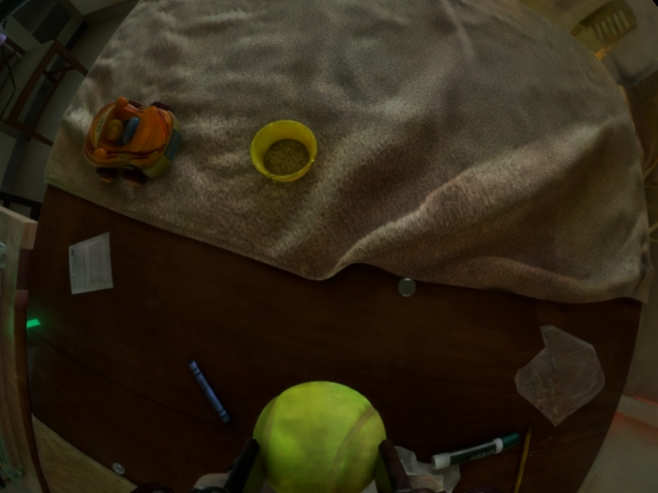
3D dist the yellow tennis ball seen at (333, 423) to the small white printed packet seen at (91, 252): 34 cm
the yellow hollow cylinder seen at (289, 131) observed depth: 26 cm
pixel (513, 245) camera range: 26 cm
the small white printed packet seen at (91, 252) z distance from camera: 26 cm
